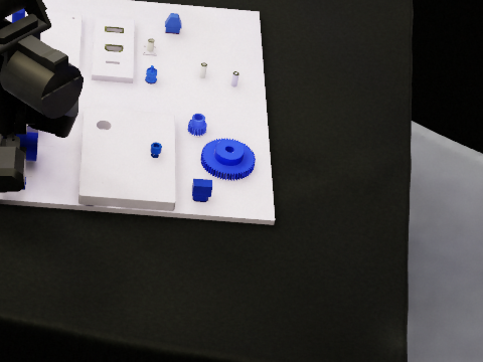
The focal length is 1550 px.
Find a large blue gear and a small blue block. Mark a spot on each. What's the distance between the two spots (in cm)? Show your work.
Large blue gear: pixel (243, 158), depth ≈ 176.1 cm
Small blue block: pixel (201, 190), depth ≈ 170.1 cm
Offset across the image ≈ 6.0 cm
Depth offset = 176.1 - 170.1 = 6.0 cm
Distance = √(offset across the image² + depth offset²) = √(6.0² + 6.0²) = 8.5 cm
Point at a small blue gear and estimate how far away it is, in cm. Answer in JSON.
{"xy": [199, 119], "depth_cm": 179.9}
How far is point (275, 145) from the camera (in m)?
1.81
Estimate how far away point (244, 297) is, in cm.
162.8
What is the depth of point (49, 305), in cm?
158.8
